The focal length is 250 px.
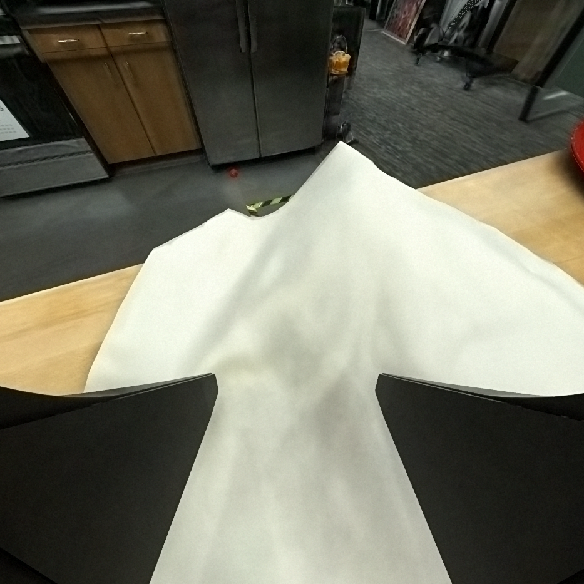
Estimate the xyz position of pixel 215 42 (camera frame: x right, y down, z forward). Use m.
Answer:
(-0.424, -1.378, 1.452)

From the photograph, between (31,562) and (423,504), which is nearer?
(31,562)

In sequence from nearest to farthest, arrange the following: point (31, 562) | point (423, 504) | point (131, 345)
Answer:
point (31, 562) < point (423, 504) < point (131, 345)

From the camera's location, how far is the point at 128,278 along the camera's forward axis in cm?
22.0

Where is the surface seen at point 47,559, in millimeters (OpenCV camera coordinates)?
(-38, 41, 38)

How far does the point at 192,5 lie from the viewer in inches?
51.99

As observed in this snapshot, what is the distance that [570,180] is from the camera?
295mm

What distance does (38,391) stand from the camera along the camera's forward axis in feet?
0.55

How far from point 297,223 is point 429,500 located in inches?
6.62

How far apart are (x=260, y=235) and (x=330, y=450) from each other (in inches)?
6.57

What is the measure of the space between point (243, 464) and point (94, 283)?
19.4 centimetres

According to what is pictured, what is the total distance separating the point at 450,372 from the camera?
0.440 feet

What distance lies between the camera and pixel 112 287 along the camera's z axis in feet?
0.70

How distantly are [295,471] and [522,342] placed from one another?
0.465ft

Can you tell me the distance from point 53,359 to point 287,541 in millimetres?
193

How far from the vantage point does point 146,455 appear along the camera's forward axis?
63 millimetres

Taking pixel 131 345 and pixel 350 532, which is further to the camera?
pixel 131 345

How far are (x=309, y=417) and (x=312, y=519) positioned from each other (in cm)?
4.4

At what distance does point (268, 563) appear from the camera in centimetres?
10.8

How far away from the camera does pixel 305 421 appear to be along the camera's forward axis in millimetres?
139

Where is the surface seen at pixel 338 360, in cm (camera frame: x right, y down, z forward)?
(2.7, 4.0, 14.8)

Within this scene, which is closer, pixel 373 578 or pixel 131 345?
pixel 373 578

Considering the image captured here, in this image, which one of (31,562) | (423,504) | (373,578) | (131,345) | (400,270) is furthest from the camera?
(131,345)
